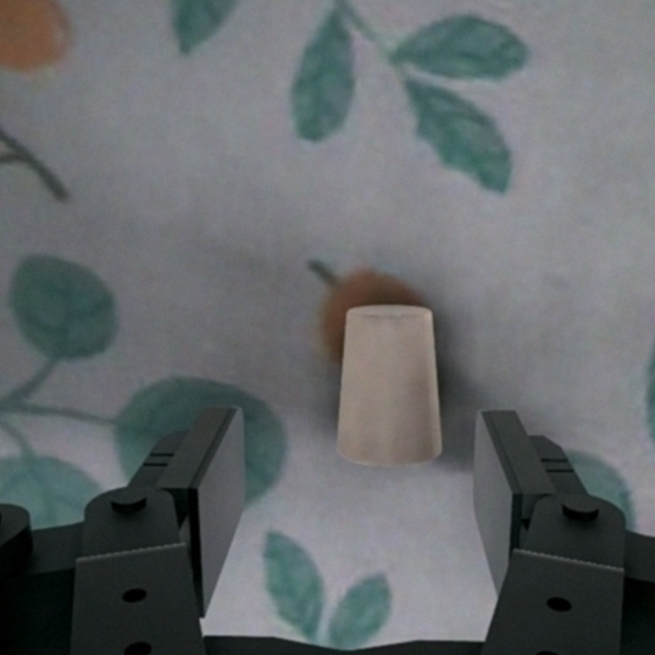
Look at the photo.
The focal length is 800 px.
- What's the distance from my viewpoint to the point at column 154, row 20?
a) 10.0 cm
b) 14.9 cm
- b
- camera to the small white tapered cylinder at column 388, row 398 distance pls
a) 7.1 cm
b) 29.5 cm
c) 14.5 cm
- c
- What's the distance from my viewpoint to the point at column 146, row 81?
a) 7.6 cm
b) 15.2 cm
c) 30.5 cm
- b
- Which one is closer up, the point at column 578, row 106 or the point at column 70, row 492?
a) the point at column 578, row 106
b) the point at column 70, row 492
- a
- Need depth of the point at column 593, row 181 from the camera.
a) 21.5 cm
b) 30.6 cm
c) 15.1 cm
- c
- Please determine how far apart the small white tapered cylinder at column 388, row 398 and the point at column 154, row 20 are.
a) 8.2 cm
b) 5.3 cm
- a
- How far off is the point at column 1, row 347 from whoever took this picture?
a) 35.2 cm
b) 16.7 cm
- b
